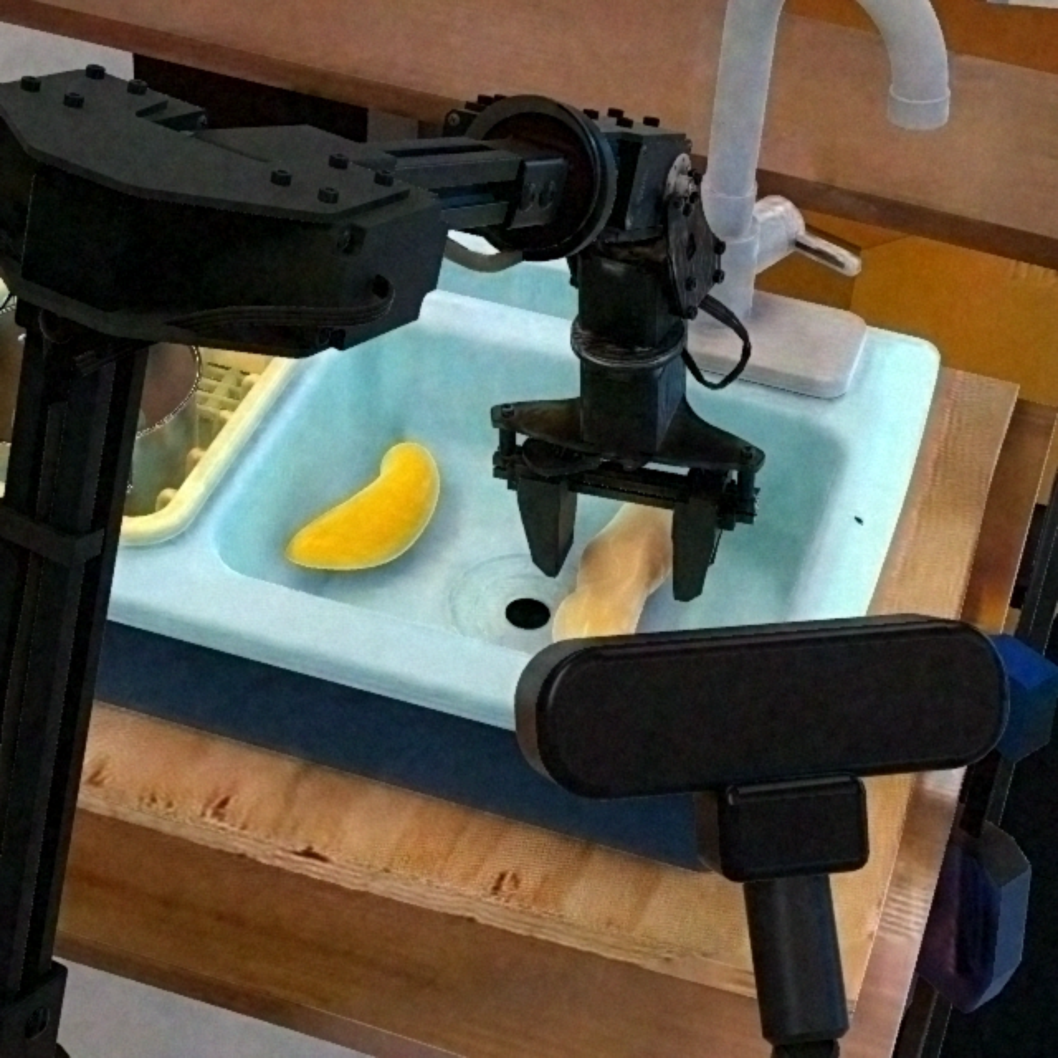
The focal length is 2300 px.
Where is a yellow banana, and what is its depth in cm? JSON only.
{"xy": [390, 513], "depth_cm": 87.3}
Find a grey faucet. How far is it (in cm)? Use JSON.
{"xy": [784, 338], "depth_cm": 91.1}
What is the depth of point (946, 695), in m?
0.42
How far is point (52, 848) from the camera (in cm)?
56.1
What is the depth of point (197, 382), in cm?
84.1
